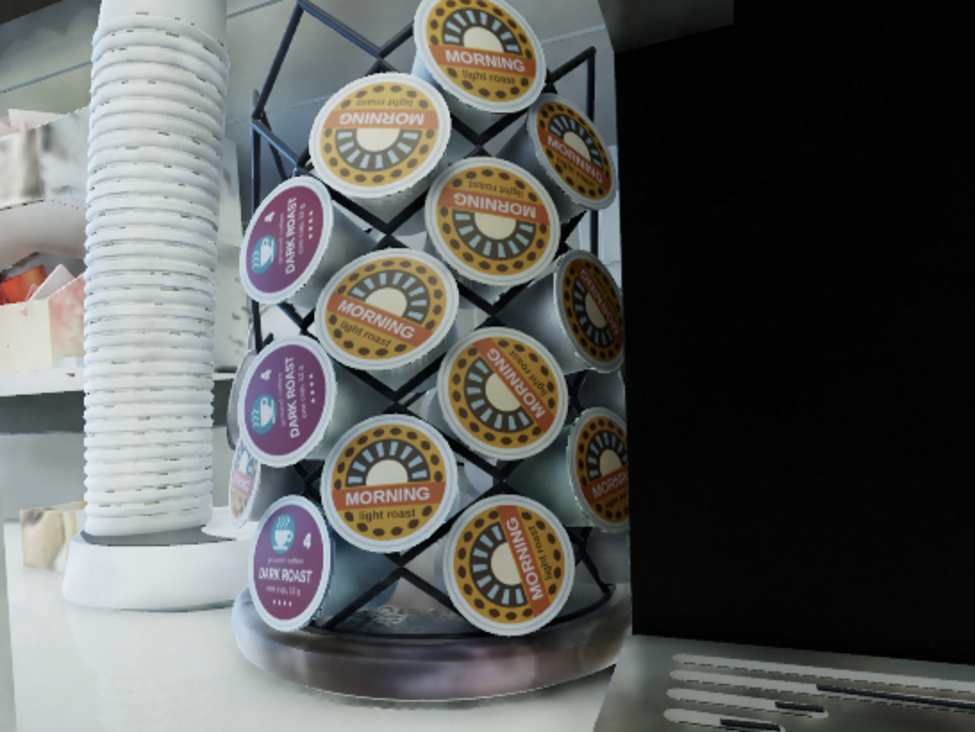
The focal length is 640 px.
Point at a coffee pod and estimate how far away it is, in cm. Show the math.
Position in the image: (525, 577)
Endpoints: (459, 516), (557, 614)
Apparent size = sqrt((557 - 459)^2 + (614 - 516)^2) = 139 px
Physical size ≈ 5.1 cm
Depth = focal length * physical size / apparent size = 640 * 5.1 / 139 = 23.5 cm
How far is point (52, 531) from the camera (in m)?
0.477
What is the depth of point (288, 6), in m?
0.624
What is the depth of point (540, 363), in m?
0.240
